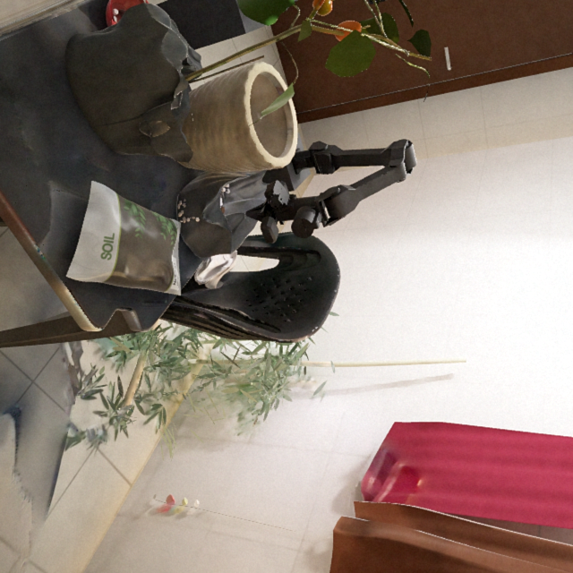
How far are the green bamboo plant at pixel (139, 337) and the surface at (53, 286) from each other (metres)? A rough figure will do.
=> 1.0 m
How far are the surface at (245, 273) and the surface at (269, 188) from each other (metres)? A rough figure will do.
=> 0.4 m
How far are the surface at (131, 292) and the surface at (218, 36) from each other (metres)? A rough figure will do.
=> 0.8 m
How far are the surface at (92, 375) and the surface at (182, 255) from each other (metres)? A rough figure will do.
=> 0.8 m
